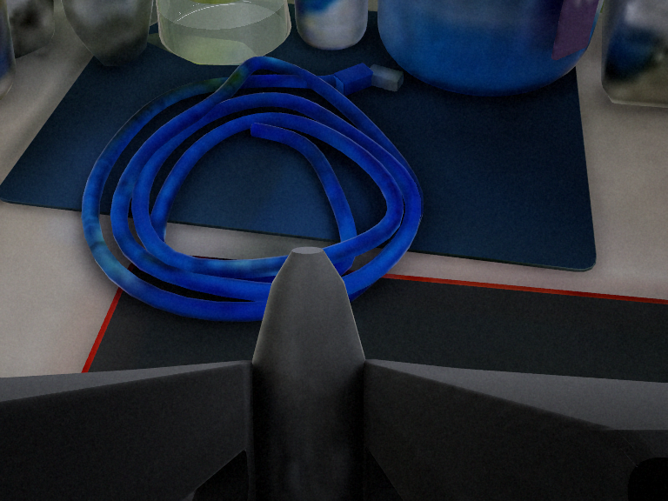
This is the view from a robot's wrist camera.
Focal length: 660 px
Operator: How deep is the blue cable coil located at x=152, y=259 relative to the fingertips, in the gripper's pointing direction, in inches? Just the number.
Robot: 7.2
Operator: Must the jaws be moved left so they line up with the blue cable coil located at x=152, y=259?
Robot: Yes.
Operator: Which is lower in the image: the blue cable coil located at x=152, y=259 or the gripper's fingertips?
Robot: The gripper's fingertips.
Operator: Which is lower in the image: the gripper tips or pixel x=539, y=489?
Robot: Pixel x=539, y=489.
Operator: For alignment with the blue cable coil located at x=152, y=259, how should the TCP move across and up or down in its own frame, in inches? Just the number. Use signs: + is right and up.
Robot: (-2.9, -1.0)
